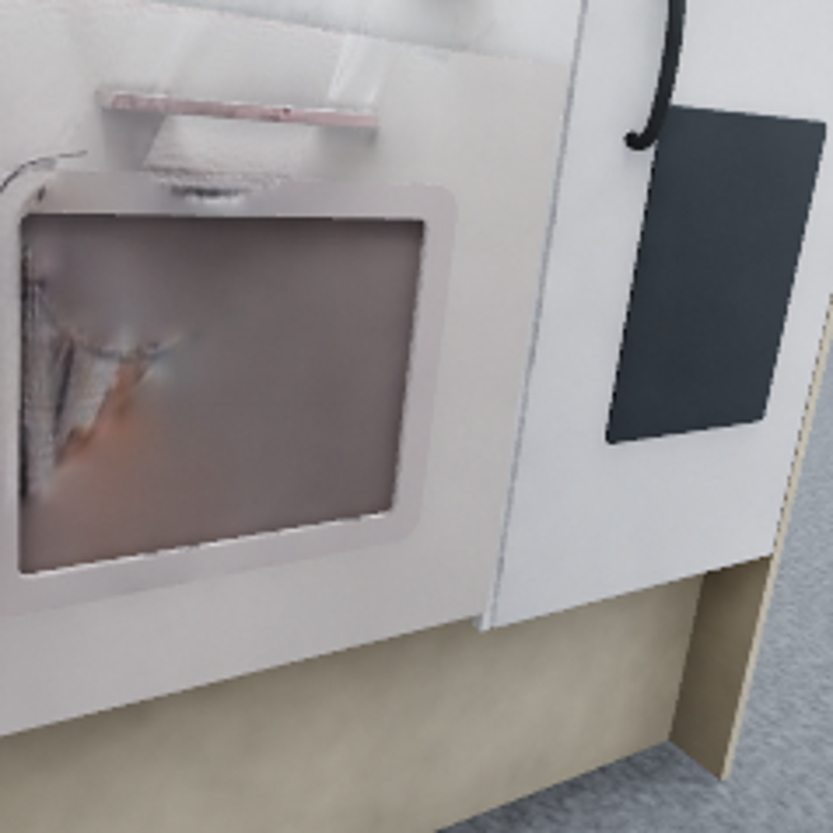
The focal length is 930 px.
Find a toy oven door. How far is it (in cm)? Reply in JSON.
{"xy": [103, 358], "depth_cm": 38.6}
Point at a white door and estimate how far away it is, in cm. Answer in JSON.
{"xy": [764, 145], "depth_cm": 55.6}
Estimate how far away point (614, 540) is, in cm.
58.9
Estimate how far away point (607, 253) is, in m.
0.518
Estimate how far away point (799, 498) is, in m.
1.330
